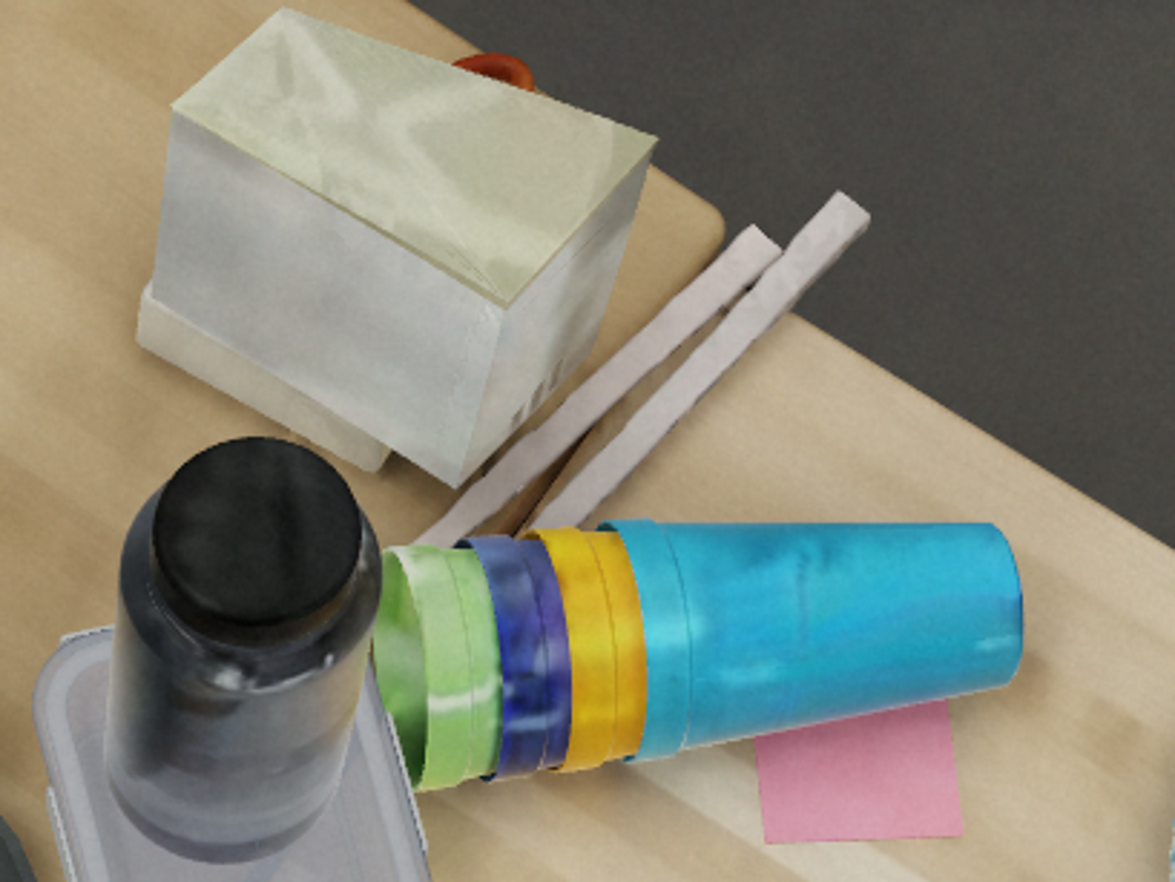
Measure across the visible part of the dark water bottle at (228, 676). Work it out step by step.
Physical size: about 8.4 cm
Opposite edges: (112, 663), (359, 692)
Size in the image = sqrt((359 - 112)^2 + (692 - 663)^2) = 249 px
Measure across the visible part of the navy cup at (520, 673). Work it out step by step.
Physical size: about 9.0 cm
Opposite edges: (505, 534), (532, 775)
Size in the image = sqrt((532 - 505)^2 + (775 - 534)^2) = 243 px
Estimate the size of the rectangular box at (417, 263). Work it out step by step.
Physical size: about 17.6 cm
Opposite edges: (164, 176), (600, 327)
Size in the image = sqrt((600 - 164)^2 + (327 - 176)^2) = 461 px
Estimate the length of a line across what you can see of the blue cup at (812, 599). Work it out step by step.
Physical size: about 7.4 cm
Opposite edges: (804, 523), (826, 720)
Size in the image = sqrt((826 - 804)^2 + (720 - 523)^2) = 198 px
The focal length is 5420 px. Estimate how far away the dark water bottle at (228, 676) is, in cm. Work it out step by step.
Depth = focal length * physical size / size in the image = 5420 * 8.4 / 249 = 182.8 cm
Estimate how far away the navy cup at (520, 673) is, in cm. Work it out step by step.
Depth = focal length * physical size / size in the image = 5420 * 9.0 / 243 = 200.7 cm
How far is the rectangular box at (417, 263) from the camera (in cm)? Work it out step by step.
Depth = focal length * physical size / size in the image = 5420 * 17.6 / 461 = 206.9 cm
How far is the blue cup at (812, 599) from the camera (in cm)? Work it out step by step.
Depth = focal length * physical size / size in the image = 5420 * 7.4 / 198 = 202.6 cm
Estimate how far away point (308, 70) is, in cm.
191.3
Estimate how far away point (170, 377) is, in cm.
208.5
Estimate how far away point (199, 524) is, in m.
1.768
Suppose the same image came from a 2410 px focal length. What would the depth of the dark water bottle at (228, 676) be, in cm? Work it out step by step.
Depth = focal length * physical size / size in the image = 2410 * 8.4 / 249 = 81.3 cm
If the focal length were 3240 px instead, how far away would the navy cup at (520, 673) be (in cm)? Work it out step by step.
Depth = focal length * physical size / size in the image = 3240 * 9.0 / 243 = 120.0 cm
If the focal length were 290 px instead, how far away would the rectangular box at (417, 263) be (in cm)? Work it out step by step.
Depth = focal length * physical size / size in the image = 290 * 17.6 / 461 = 11.1 cm
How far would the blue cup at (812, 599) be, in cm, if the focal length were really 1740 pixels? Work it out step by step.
Depth = focal length * physical size / size in the image = 1740 * 7.4 / 198 = 65.0 cm
